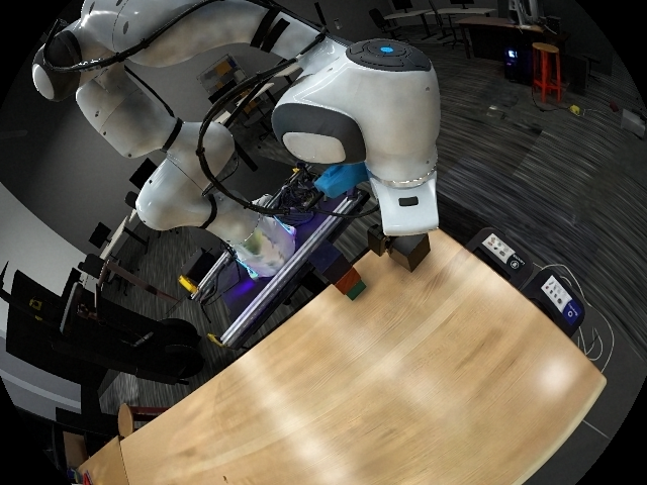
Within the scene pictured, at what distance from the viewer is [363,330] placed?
1.492 ft

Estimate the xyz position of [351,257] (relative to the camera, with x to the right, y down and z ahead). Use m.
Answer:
(0.208, 0.110, 1.795)

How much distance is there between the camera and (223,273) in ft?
2.46

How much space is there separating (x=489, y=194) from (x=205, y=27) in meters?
1.93

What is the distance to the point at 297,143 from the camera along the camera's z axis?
230 mm

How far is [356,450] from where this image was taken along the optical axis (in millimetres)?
321

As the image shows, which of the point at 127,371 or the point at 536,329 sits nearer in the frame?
the point at 536,329

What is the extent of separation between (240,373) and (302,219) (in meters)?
0.46

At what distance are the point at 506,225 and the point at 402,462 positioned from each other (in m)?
1.61

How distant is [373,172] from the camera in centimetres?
25.3

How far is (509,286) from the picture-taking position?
1.173 ft

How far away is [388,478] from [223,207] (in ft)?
2.01

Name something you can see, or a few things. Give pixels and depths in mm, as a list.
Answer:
- orange block (344, 284): 447 mm
- dark blue block (328, 265): 399 mm

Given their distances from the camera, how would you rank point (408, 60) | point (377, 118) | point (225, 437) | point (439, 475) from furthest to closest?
1. point (225, 437)
2. point (439, 475)
3. point (377, 118)
4. point (408, 60)

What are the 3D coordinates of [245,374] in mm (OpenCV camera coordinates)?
(-193, 325, 512)

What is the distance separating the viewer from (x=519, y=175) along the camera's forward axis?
143.5 centimetres

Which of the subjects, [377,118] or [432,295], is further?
[432,295]

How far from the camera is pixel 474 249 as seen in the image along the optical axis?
0.87 m
